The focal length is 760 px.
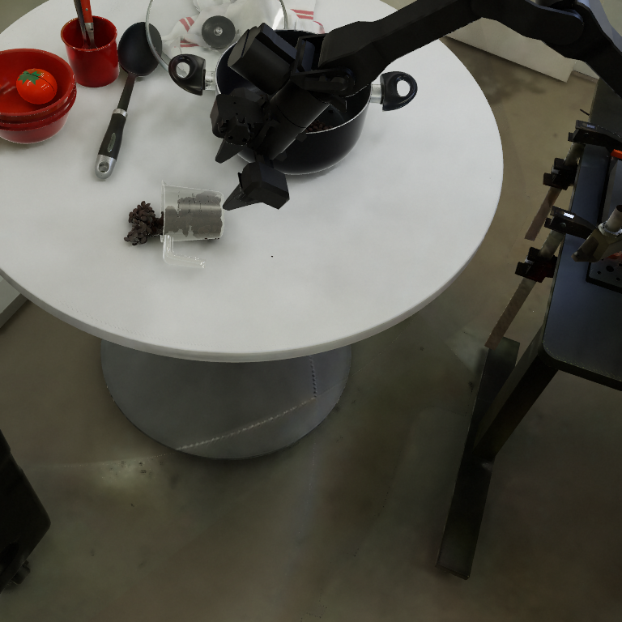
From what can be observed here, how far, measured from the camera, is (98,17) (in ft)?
4.123

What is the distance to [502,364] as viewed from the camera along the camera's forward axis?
72.47 inches

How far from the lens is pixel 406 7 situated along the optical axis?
33.70 inches

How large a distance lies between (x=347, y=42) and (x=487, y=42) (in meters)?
1.909

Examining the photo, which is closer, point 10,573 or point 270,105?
point 270,105

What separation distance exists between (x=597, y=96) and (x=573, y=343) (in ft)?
1.621

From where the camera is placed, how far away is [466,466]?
5.510 ft

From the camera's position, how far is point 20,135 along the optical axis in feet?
3.784

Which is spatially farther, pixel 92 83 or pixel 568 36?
pixel 92 83

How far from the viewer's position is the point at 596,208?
1.083m

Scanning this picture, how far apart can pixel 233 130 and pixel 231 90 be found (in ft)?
1.242

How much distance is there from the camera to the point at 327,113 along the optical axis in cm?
129.5

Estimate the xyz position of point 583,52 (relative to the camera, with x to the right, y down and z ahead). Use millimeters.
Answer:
(296, -281, 827)

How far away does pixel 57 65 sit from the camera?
1200 millimetres

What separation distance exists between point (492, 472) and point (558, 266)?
2.583ft

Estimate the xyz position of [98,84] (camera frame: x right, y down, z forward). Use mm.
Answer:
(-356, -379, 1274)

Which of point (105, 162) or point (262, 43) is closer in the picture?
point (262, 43)
